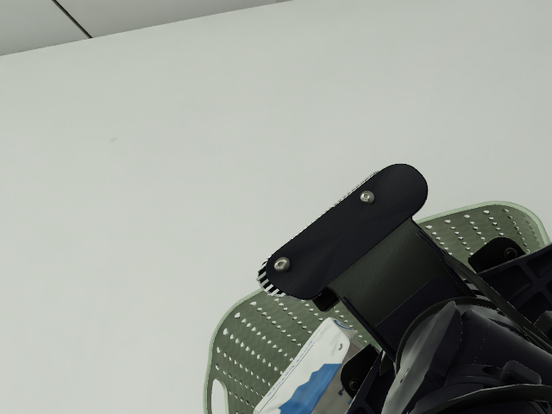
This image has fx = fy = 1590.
closer to viewer the point at (488, 289) vs the point at (535, 40):
The point at (488, 289)
lens-to-point at (81, 92) distance:
47.5 in
measured depth of the point at (188, 396):
40.5 in
viewer distance to the point at (20, 97):
48.6 in
the point at (525, 385) camera range:
20.9 in
